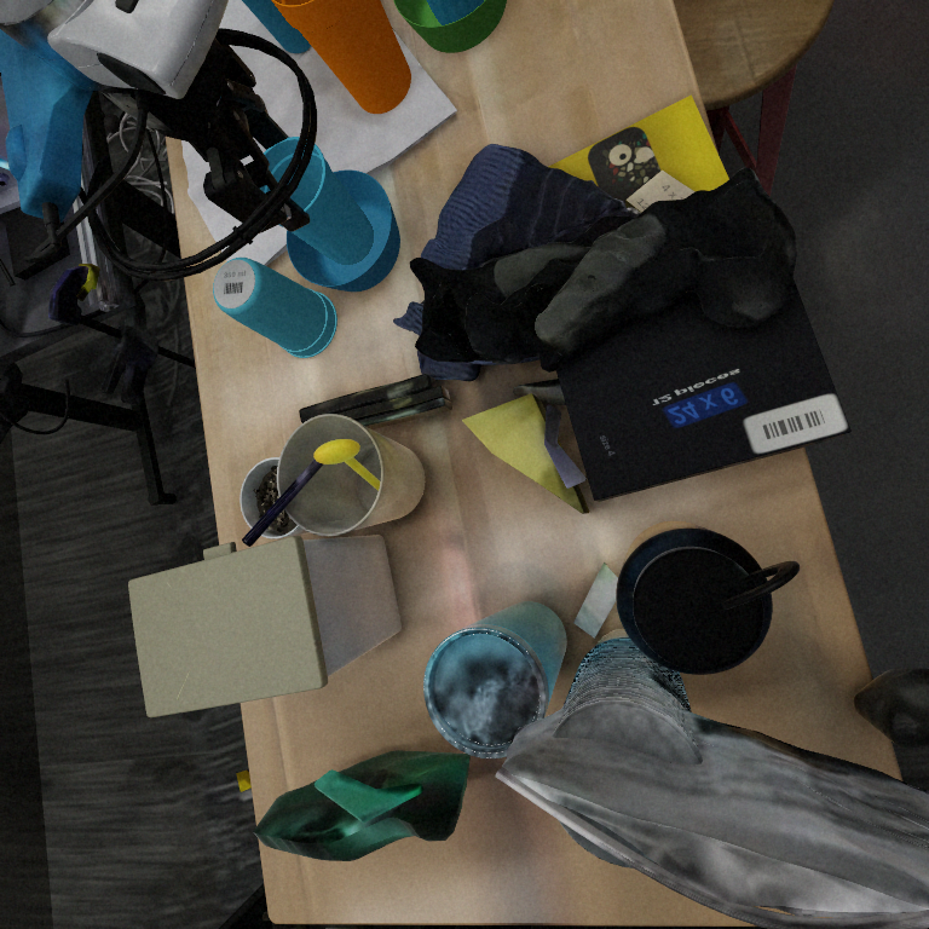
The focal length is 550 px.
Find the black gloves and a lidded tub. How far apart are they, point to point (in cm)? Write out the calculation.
Black gloves: pixel (652, 265), depth ≈ 41.0 cm
Lidded tub: pixel (281, 613), depth ≈ 41.2 cm
Offset in the image plane ≈ 37.9 cm
Depth offset = 41.2 − 41.0 = 0.2 cm
Straight-line distance = √(offset in the image plane² + depth offset²) = √(37.9² + 0.2²) = 37.9 cm
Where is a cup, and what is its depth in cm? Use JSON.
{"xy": [319, 482], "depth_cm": 51.9}
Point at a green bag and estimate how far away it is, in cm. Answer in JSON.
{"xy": [393, 812], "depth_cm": 39.1}
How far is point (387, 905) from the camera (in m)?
0.531
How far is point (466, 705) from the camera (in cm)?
36.6
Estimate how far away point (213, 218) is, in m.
0.656
